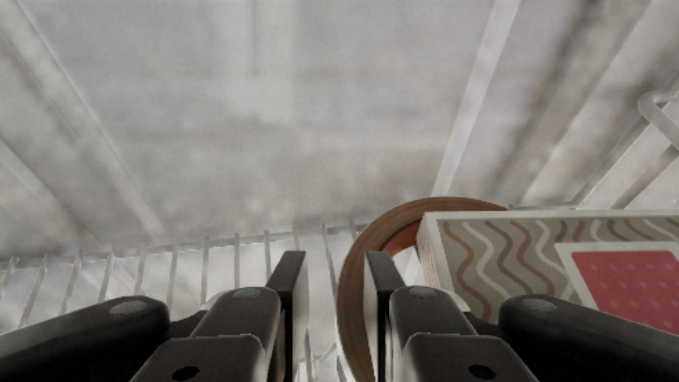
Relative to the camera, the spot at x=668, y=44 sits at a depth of 4.6 inches.
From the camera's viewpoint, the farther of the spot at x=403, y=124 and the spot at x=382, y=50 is the spot at x=403, y=124.
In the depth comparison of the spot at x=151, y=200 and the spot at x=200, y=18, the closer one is the spot at x=200, y=18.
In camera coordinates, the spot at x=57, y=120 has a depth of 4.5 inches.
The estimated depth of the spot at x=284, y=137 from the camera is 5.0 inches.
